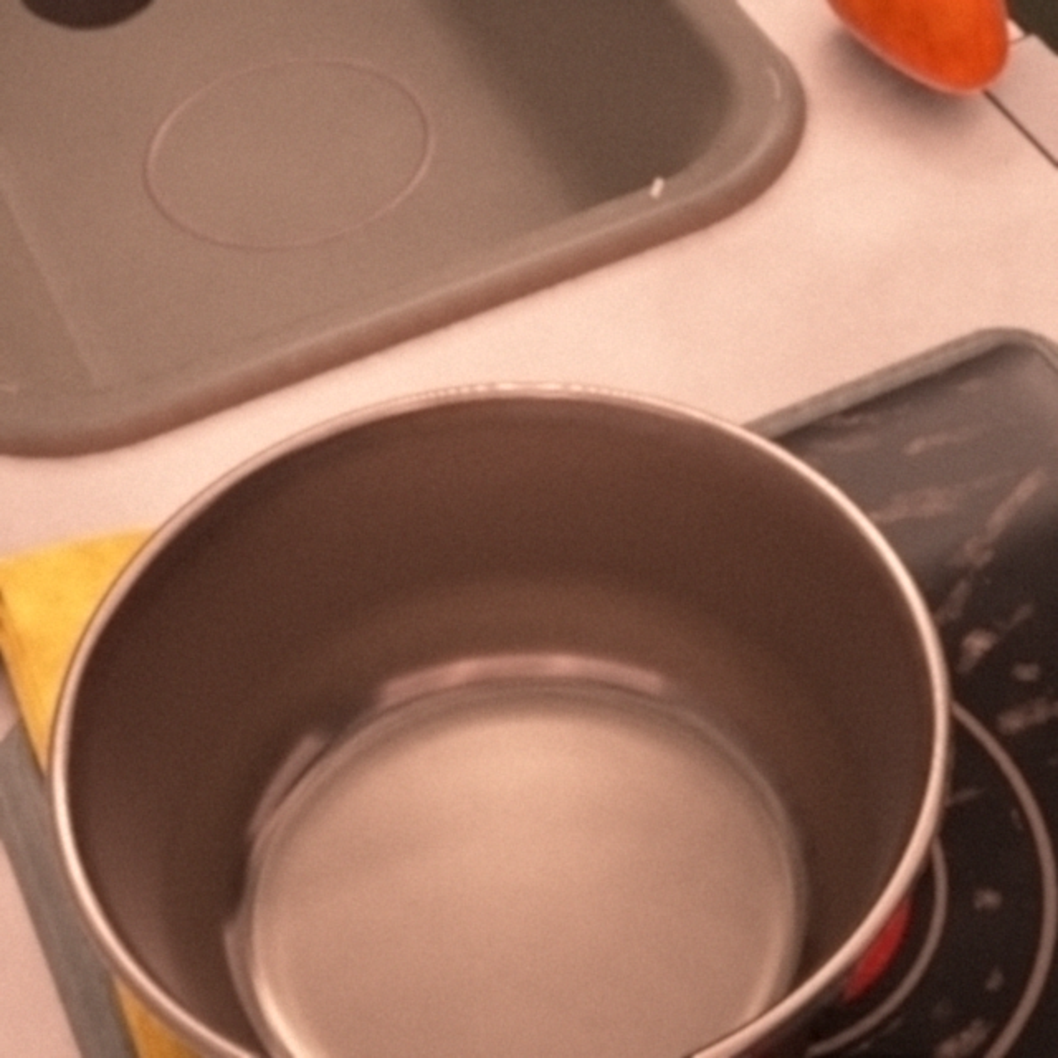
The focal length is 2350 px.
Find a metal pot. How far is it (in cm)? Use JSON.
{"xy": [328, 799], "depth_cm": 35.7}
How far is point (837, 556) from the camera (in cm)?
32.3
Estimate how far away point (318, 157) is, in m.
0.555
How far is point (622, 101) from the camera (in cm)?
51.7
